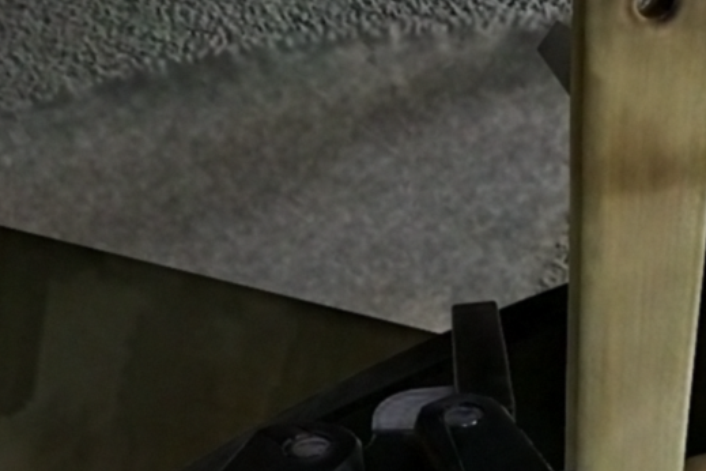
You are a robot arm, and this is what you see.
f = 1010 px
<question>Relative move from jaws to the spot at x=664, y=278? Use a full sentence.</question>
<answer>Measured from the fingertips in the gripper frame, the spot at x=664, y=278 lies 1.0 cm to the right, 0.4 cm up and 2.0 cm forward.</answer>
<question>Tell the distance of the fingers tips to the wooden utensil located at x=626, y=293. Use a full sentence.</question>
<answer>The wooden utensil located at x=626, y=293 sits 1.8 cm from the gripper's fingertips.</answer>
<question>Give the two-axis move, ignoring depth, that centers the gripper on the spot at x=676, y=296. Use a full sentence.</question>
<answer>Centering the claw on the spot at x=676, y=296 means moving it 1.2 cm to the right and 0.0 cm up.</answer>
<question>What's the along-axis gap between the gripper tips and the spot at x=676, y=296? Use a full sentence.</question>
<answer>The along-axis distance from the fingertips to the spot at x=676, y=296 works out to 2.0 cm.</answer>
